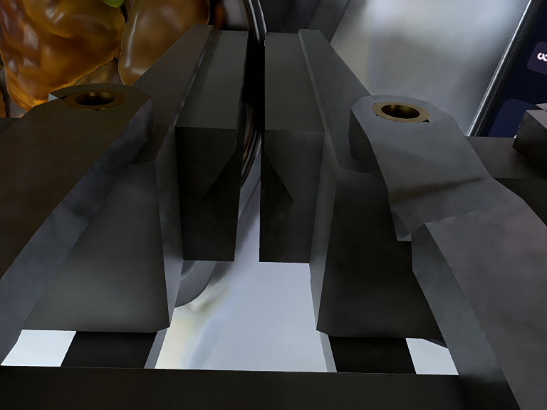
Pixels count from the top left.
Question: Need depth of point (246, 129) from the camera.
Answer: approximately 0.122 meters

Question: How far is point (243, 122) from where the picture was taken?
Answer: approximately 0.106 meters

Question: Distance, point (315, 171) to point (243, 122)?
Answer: approximately 0.048 meters

